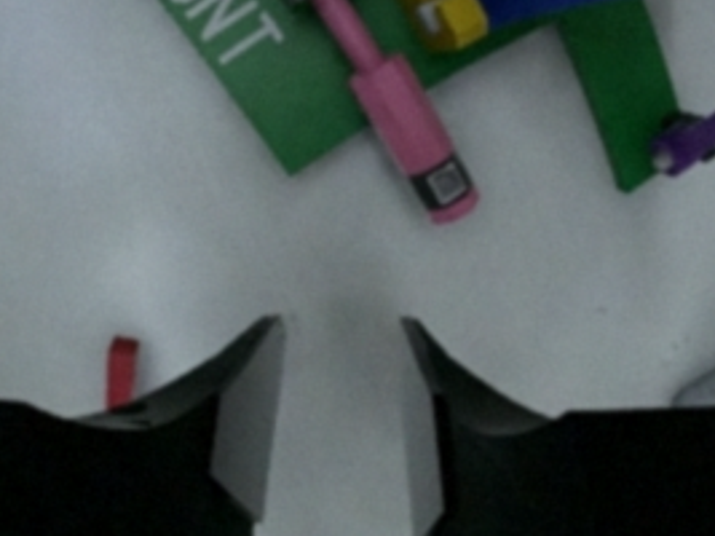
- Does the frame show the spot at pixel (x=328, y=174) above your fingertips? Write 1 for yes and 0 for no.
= 1
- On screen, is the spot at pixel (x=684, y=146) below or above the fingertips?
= above
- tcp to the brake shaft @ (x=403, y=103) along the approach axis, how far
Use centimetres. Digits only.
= 5.5
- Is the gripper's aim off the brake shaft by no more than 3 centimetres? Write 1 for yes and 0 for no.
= 0
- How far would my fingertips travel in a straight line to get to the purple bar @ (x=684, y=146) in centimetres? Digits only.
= 15.9
